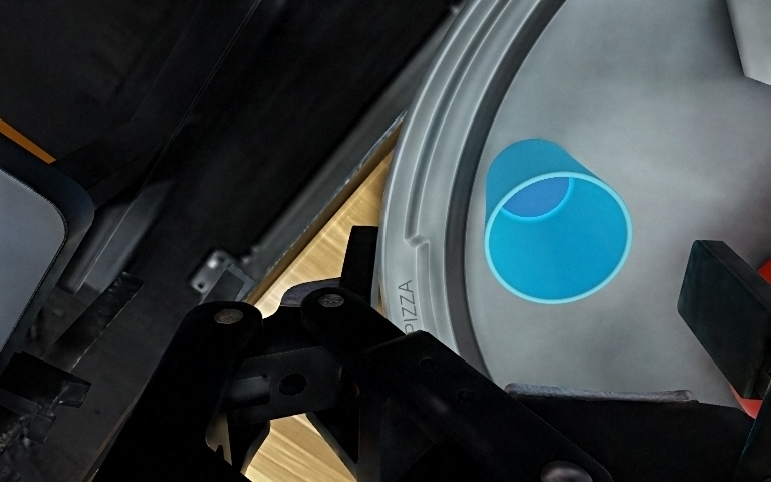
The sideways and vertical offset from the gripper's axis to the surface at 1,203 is 0.191 m to the left and 0.012 m down.
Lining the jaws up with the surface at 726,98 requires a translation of 0.074 m to the right and 0.031 m up.
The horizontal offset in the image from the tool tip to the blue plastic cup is 0.025 m to the right.
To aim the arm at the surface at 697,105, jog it 0.065 m to the right and 0.029 m up.
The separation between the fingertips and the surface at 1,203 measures 0.201 m.
